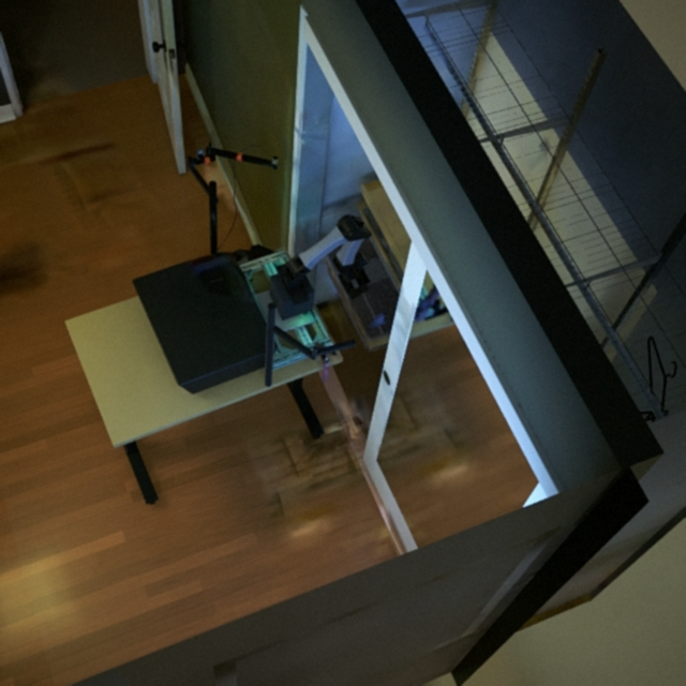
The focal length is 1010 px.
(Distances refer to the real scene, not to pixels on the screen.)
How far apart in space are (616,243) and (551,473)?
3.775 feet

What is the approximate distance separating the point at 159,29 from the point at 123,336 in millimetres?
1878

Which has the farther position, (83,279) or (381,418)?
(83,279)

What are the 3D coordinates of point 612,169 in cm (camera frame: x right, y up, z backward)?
(90.8, 58.3, -341.4)

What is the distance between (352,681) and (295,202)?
1.996m

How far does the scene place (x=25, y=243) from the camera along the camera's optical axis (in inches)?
211.81

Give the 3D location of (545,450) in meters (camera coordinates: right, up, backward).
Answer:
(0.542, -0.289, -2.720)

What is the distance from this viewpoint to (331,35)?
3.294 metres

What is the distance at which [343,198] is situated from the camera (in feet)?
15.008

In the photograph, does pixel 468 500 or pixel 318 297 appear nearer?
pixel 468 500

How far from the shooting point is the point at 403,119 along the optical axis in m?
2.935

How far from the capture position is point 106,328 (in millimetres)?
4219

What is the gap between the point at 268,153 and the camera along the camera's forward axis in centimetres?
463.6

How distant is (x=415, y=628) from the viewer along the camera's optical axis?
10.199 ft

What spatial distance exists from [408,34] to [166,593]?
2.761 metres

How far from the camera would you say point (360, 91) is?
3.201 m

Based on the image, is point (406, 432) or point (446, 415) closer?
point (446, 415)
